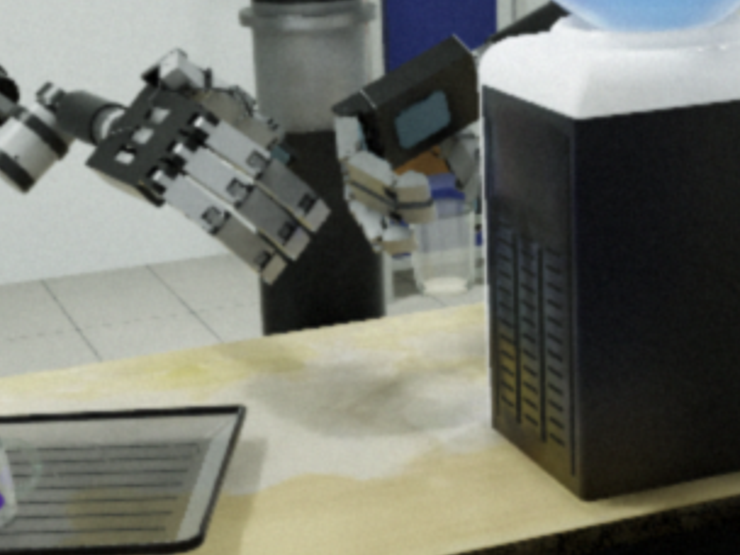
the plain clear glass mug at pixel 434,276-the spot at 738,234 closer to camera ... The spot at 738,234
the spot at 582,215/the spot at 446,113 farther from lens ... The spot at 446,113
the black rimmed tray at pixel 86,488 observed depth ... 1.54 metres
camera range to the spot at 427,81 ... 1.79 metres
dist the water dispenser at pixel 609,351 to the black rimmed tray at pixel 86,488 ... 0.47 metres
